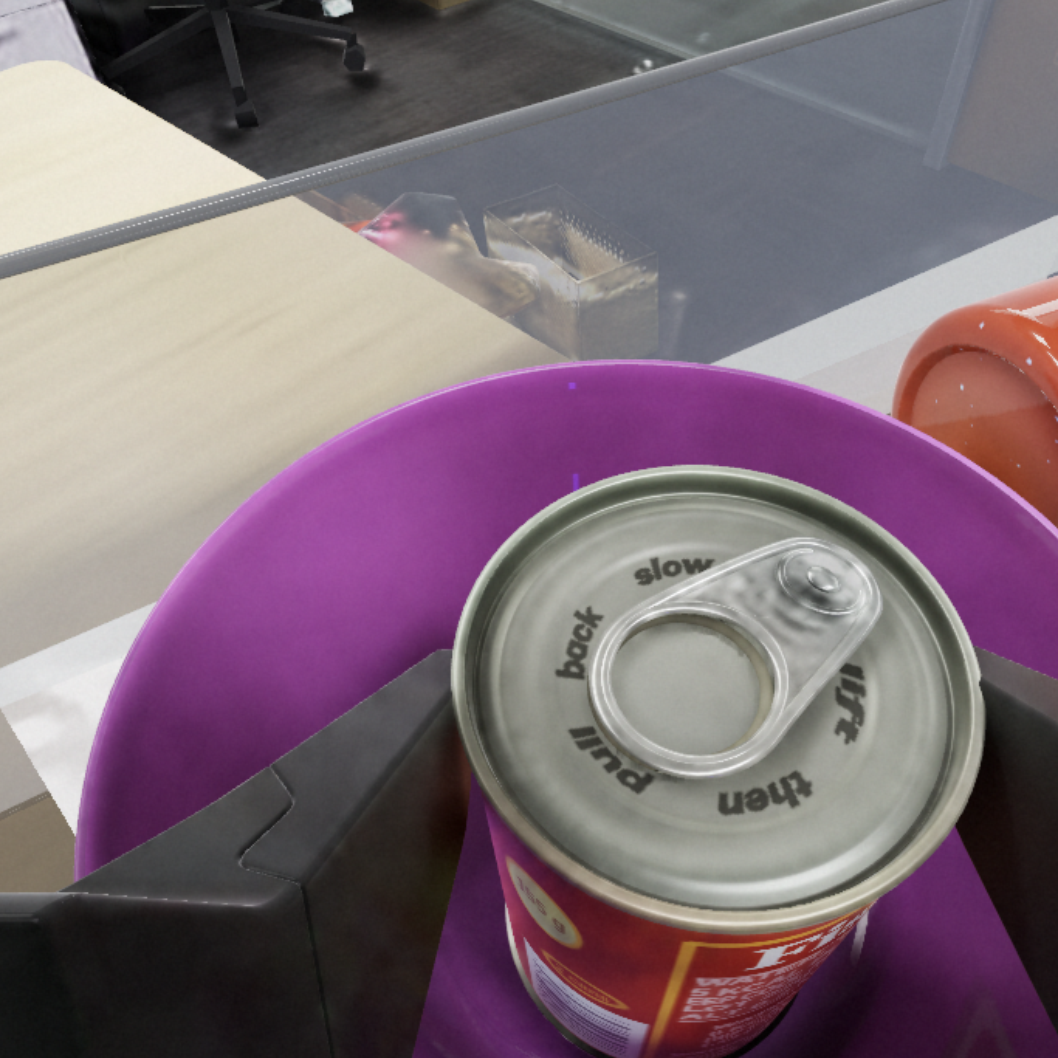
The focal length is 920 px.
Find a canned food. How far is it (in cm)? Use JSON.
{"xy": [614, 645], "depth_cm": 9.8}
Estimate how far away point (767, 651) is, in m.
0.097
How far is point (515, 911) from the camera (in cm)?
12.3
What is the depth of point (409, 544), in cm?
18.8
